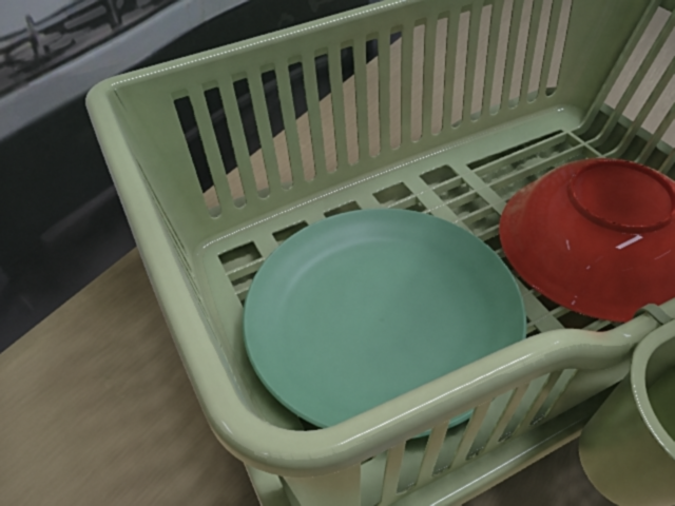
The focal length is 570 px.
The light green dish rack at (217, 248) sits 0.440 m from the camera.
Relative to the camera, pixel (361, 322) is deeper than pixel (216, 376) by 0.180 m.
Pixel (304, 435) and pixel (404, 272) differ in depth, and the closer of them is pixel (304, 435).
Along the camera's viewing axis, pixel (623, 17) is 0.480 m out.
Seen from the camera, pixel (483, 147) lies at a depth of 0.503 m.
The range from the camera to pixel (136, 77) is 0.348 m.
